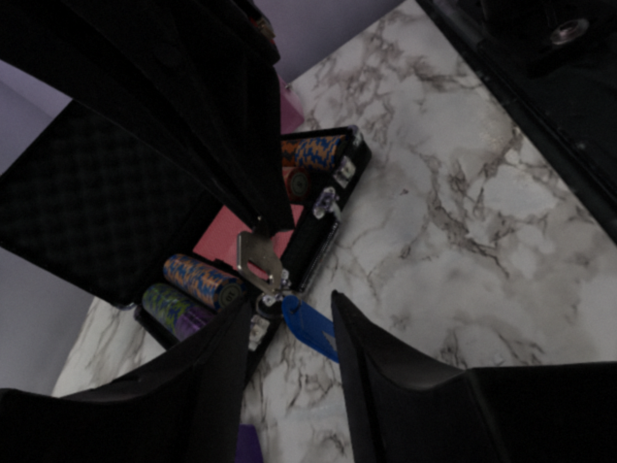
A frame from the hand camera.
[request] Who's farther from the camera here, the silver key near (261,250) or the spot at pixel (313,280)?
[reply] I'd go with the spot at pixel (313,280).
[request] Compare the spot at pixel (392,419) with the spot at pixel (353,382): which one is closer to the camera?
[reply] Closer: the spot at pixel (392,419)
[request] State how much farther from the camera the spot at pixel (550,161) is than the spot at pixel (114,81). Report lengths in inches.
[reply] Something like 6.3 in.
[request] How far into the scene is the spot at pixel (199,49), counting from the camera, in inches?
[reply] It's 5.4 in away.
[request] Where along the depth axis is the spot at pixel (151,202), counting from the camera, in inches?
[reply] Approximately 18.0 in.
